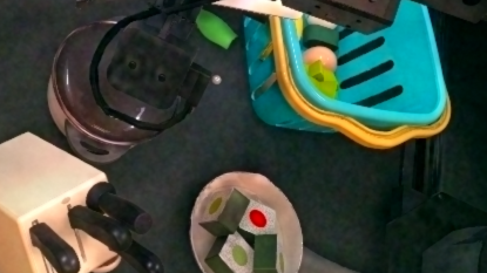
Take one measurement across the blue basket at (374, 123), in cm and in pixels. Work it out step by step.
Actual span ≈ 19.2 cm
Edges: (250, 90), (441, 66)
Span in the image = √((441 - 250)² + (90 - 66)²) = 193 px
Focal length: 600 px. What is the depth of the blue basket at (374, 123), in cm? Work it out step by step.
Distance from the camera = focal length · actual span / span in the image = 600 · 19.2 / 193 = 59.7 cm
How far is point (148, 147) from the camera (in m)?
0.60
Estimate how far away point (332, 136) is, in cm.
68.9
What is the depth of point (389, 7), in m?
0.27
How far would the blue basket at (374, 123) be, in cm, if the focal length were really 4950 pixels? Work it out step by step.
Distance from the camera = focal length · actual span / span in the image = 4950 · 19.2 / 193 = 492.4 cm
